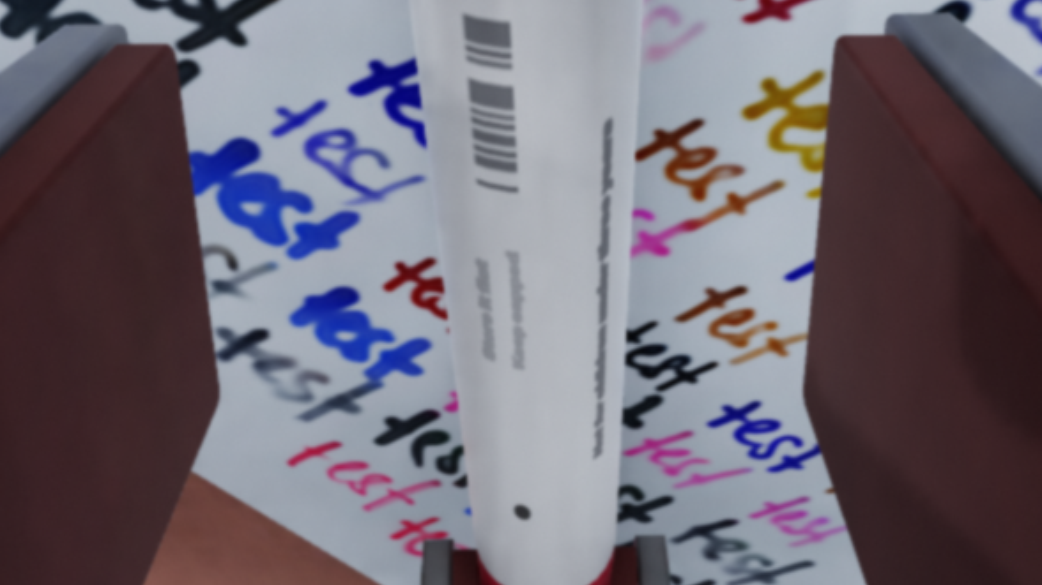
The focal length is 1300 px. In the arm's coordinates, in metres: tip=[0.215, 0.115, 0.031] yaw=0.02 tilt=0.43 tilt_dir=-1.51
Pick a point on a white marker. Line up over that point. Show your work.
White marker: pixel (542, 287)
Spot straight below the gripper: (504, 55)
Gap right in the picture ≈ 0.002 m
Gap up in the picture ≈ -0.025 m
Picture right, in the arm's axes = (cos(yaw), sin(yaw)) = (cos(0.02), sin(0.02)) = (1.000, 0.020)
Picture up, in the arm's axes = (-sin(yaw), cos(yaw)) = (-0.020, 1.000)
Move = gap right * picture right + gap up * picture up = 0.002 * (1.000, 0.020) + (-0.025) * (-0.020, 1.000) = (0.003, -0.025) m
Goal = tip + move = (0.215, 0.115) + (0.003, -0.025) = (0.218, 0.090) m
Distance to move = sqrt(0.003^2 + (-0.025)^2) = 0.025 m
Already lined up (within 0.02 m)? 0.025 >= 0.02, so no
